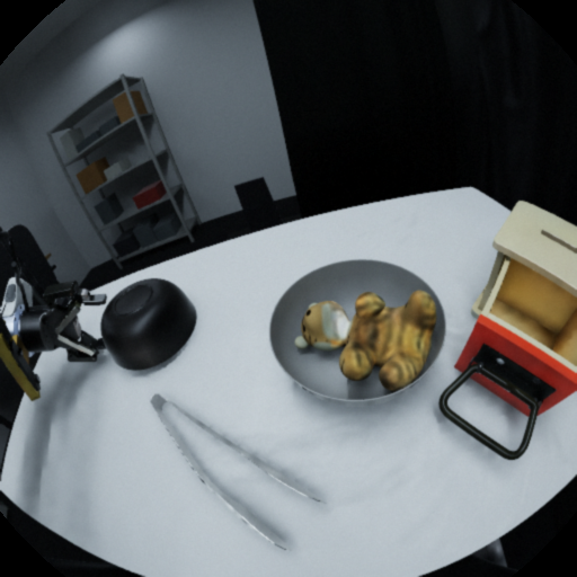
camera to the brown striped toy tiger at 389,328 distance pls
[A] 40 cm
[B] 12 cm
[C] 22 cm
C
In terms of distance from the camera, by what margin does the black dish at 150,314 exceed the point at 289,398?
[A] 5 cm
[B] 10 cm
A
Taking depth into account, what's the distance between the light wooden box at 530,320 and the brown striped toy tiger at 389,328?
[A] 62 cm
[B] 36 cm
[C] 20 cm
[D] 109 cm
C
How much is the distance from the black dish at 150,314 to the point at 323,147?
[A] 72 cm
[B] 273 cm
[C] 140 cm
A
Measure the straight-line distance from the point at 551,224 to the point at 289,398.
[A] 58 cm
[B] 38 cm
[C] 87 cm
B
